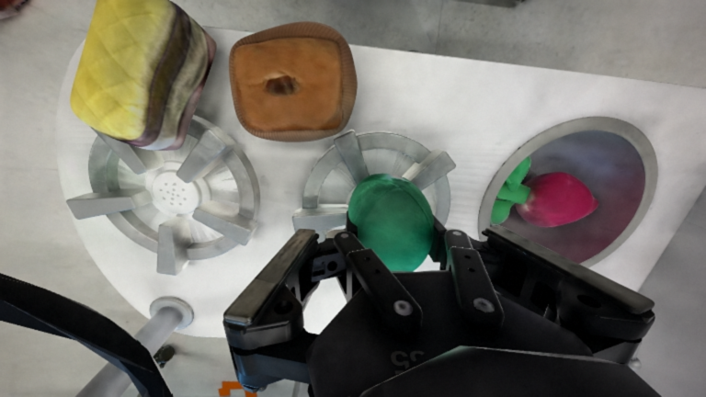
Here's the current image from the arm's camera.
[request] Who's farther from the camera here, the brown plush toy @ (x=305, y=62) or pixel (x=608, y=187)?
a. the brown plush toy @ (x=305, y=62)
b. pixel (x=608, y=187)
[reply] b. pixel (x=608, y=187)
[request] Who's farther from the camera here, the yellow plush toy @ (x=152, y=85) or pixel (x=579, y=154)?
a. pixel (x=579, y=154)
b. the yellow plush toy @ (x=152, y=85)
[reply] a. pixel (x=579, y=154)
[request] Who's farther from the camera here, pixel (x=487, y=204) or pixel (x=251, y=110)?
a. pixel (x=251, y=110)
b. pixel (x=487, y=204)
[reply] b. pixel (x=487, y=204)
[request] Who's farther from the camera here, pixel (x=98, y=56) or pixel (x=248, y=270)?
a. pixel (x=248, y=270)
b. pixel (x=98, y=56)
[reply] a. pixel (x=248, y=270)
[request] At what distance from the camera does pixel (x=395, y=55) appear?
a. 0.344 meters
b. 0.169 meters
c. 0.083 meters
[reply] b. 0.169 meters
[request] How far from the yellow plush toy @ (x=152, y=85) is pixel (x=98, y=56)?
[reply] 0.023 meters
